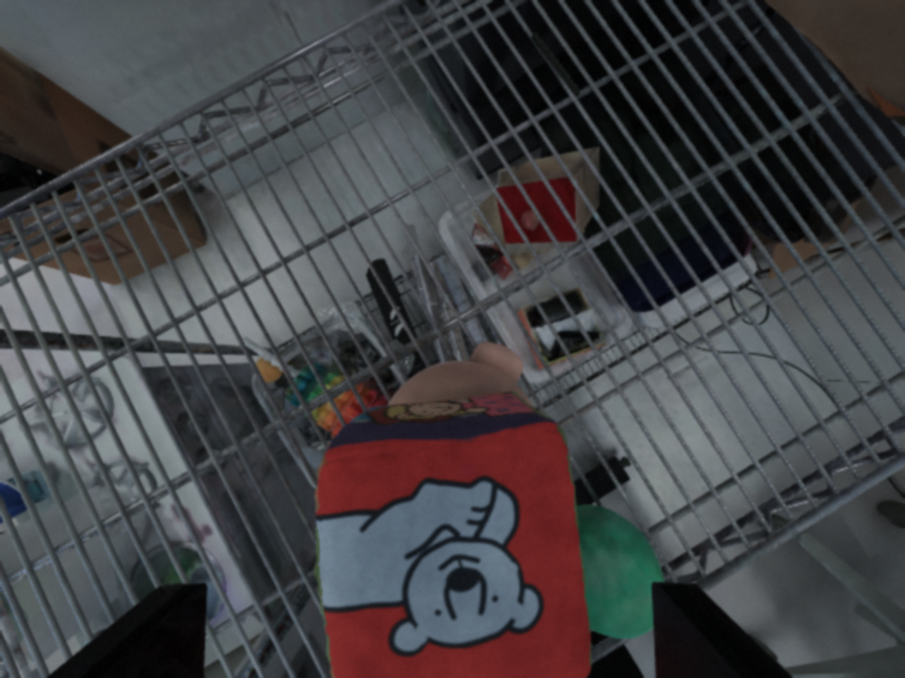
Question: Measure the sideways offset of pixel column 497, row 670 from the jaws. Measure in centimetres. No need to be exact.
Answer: 2 cm to the right or so.

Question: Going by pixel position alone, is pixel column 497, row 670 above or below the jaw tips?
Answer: In the picture, pixel column 497, row 670 is below the jaw tips.

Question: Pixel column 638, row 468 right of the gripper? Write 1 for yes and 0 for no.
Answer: 1

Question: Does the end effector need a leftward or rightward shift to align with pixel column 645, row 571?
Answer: Confirmed: right.

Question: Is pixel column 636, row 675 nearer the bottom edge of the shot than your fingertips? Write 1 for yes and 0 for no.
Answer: 1.

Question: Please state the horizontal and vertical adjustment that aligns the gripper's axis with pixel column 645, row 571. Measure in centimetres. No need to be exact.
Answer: The gripper should go 11 cm to the right and 7 cm down.

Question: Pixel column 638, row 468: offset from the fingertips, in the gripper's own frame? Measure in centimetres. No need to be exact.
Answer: The hand-frame displacement from the fingertips to pixel column 638, row 468 is 15 cm to the right, 3 cm down and 15 cm forward.

